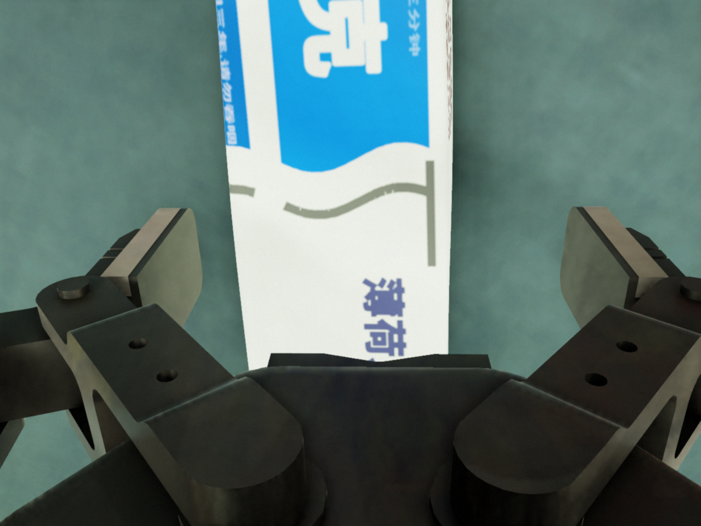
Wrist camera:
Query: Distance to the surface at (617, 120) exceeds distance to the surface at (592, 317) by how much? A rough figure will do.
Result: It's 7 centimeters deeper.
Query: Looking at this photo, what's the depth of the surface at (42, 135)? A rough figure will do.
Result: It's about 21 centimeters away.
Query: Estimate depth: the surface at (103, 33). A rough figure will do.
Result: Its depth is about 19 centimeters.
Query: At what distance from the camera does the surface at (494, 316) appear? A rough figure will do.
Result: I'd estimate 23 centimeters.
